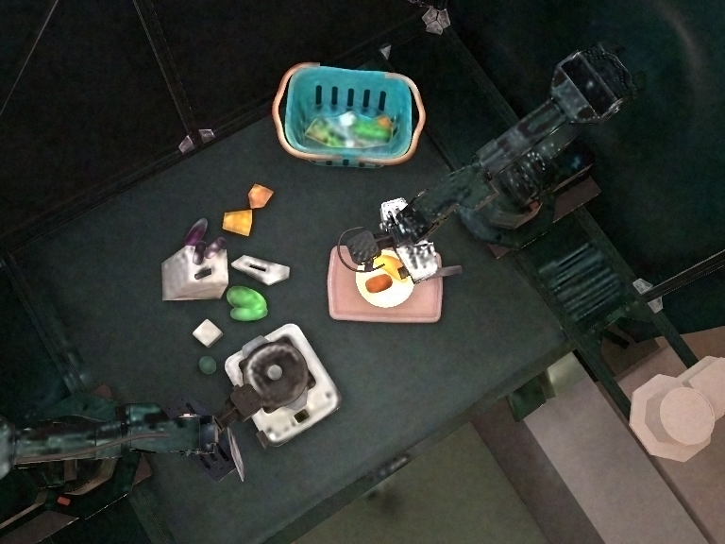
I want to know how far point [564, 543] is from the camera. Report lengths in feet. -> approx. 5.9 feet
Distance from camera: which is greater, the dark cookware @ [276, 370] or the teal basket @ [311, 90]? -> the teal basket
Determine whether the white holder @ [193, 286] is positioned at a distance of less than 7.3 feet from the camera. Return a boolean. -> true
What's the depth to the white slotted slab @ [270, 277]? Report lengths in feet. -> approx. 4.3 feet
Give me the range from the camera to point [211, 418]. Report lengths in feet. -> approx. 3.4 feet
In this picture, how far from the camera is point [537, 482]? Report lengths in feet. -> approx. 5.6 feet
How far away from the viewer does point [198, 291] sit? Report lengths in feet. -> approx. 4.1 feet
Is point [368, 123] nearer to the camera than point [289, 365], or the other way round? -> point [289, 365]
